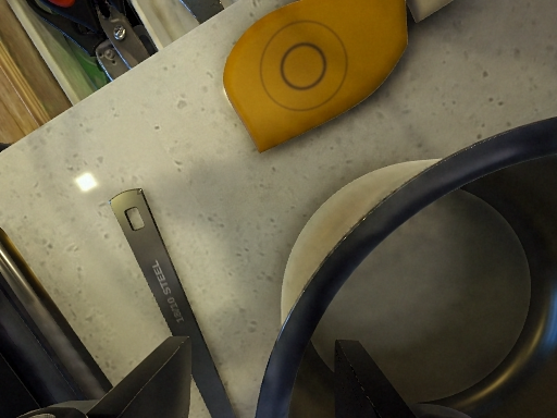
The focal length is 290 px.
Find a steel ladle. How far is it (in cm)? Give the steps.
Location: (182, 315)
Edges: (162, 312), (187, 300)
Size in pixels = √((187 − 162)² + (312 − 300)²) = 28 px
Real size ≈ 1.8 cm
Distance = focal length × real size ÷ size in pixels = 290 × 1.8 ÷ 28 = 18.6 cm
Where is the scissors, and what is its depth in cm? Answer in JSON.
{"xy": [111, 69], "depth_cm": 27.4}
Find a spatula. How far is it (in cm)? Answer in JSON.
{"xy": [309, 84], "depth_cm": 15.7}
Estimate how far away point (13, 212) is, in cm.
17.5
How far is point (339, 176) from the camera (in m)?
0.17
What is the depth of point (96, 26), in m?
0.26
